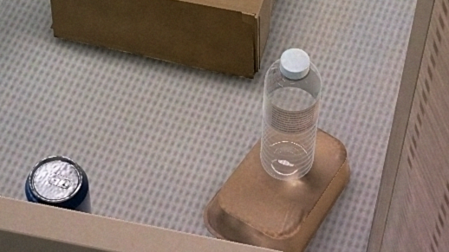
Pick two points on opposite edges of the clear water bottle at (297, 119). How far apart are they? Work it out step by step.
Actual span ≈ 5.9 cm
Edges: (262, 118), (317, 121)
Span in pixels = √((317 − 262)² + (121 − 118)²) = 55 px
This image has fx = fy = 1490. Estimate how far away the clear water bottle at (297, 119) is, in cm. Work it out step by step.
Depth = focal length × actual span / span in pixels = 1490 × 5.9 / 55 = 159.8 cm
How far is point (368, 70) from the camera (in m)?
1.817
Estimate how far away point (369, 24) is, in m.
1.860
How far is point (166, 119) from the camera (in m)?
1.762
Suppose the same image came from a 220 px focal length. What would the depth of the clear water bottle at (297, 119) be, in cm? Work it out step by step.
Depth = focal length × actual span / span in pixels = 220 × 5.9 / 55 = 23.6 cm
